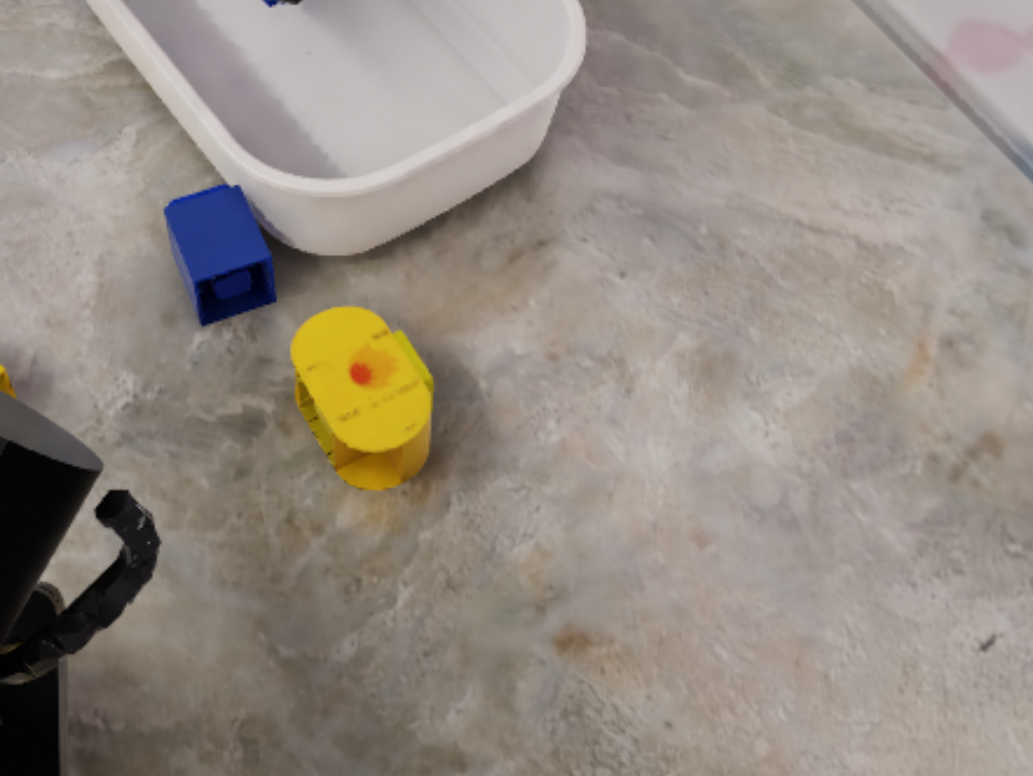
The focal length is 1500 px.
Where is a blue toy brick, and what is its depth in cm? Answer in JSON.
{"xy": [226, 221], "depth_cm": 58.7}
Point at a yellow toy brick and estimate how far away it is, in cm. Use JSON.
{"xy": [366, 399], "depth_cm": 54.2}
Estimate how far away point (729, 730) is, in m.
0.51
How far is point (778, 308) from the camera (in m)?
0.61
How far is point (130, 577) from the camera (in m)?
0.31
